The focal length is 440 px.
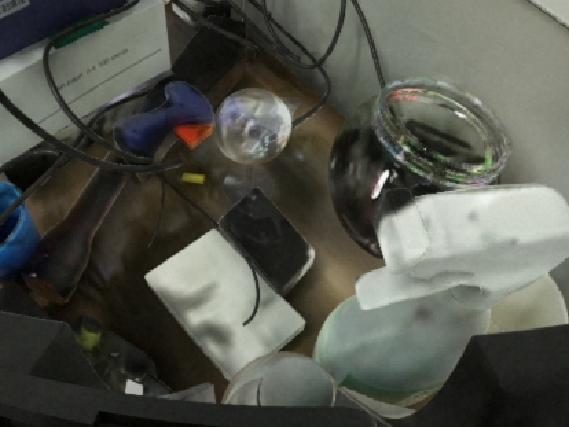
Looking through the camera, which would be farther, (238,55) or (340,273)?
(238,55)

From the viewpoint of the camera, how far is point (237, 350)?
1.102ft

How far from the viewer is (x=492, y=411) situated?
0.153 feet

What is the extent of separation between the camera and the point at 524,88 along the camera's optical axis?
354mm

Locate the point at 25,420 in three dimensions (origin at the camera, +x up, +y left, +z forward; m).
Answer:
(-0.024, 0.028, 0.039)

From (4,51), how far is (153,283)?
251 millimetres

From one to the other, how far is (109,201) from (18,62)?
0.159m

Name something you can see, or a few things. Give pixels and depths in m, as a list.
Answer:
- clear sphere (241, 121): 0.345 m

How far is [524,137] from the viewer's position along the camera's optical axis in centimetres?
38.1

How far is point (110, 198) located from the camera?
1.314ft

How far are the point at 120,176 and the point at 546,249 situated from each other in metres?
0.380

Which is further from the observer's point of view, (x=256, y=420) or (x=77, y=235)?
(x=77, y=235)

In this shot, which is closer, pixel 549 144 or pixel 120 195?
pixel 549 144

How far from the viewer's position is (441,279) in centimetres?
14.5

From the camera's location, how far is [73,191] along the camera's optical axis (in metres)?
0.428

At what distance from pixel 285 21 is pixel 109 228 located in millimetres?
396

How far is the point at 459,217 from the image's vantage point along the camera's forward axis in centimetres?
13.7

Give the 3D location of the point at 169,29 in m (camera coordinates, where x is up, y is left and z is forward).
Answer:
(0.278, 0.173, 0.606)
